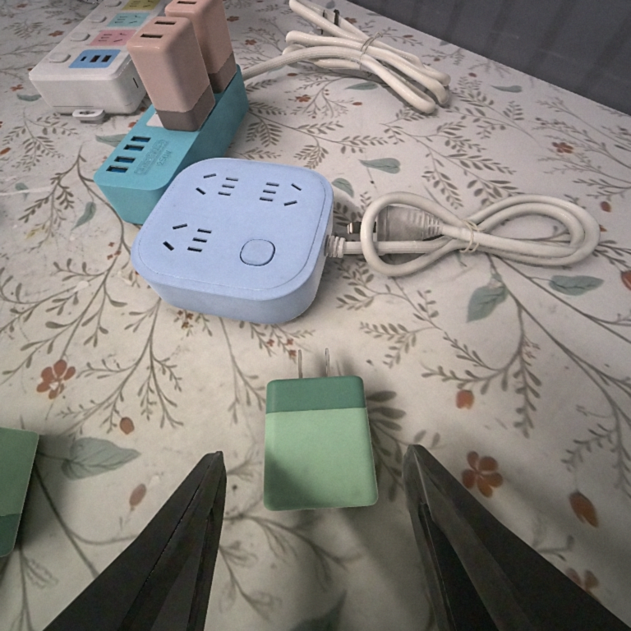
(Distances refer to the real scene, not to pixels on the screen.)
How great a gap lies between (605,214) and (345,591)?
0.866 ft

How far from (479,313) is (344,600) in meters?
0.14

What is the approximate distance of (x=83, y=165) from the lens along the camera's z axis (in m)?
0.23

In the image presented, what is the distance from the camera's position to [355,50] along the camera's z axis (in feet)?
0.85

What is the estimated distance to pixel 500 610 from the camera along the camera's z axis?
52mm

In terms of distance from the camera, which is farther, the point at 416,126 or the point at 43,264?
the point at 416,126

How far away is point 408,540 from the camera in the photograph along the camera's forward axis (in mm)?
113

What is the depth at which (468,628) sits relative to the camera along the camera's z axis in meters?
0.07

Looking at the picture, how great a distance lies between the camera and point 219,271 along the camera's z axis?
0.454 ft

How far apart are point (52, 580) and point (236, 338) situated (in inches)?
4.53

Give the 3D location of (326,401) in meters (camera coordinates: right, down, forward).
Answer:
(0.004, 0.034, 0.113)

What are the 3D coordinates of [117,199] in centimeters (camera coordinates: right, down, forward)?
(-12.3, -7.2, 17.8)

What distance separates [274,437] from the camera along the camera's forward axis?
0.11 metres

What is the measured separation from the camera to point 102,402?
0.14 m

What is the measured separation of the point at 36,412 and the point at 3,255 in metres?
0.12

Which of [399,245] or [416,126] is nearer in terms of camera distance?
[399,245]

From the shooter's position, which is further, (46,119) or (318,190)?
(46,119)
